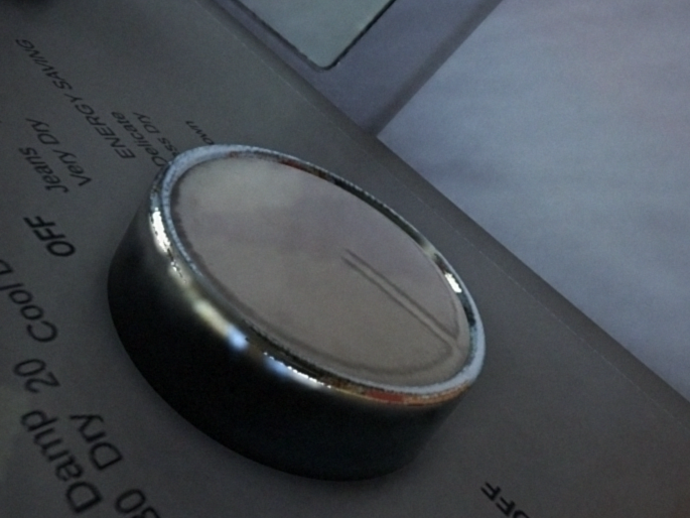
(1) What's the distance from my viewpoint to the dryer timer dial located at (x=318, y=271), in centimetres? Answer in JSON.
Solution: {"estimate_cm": 10.0}
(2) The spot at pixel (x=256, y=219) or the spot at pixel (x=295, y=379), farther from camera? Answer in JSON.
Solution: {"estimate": "spot at pixel (x=256, y=219)"}
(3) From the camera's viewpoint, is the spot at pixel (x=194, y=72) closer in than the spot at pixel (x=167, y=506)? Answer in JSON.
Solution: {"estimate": false}
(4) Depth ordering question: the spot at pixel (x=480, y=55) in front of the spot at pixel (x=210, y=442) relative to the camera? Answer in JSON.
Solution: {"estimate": false}
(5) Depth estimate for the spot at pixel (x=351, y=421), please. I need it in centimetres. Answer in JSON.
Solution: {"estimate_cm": 8.4}
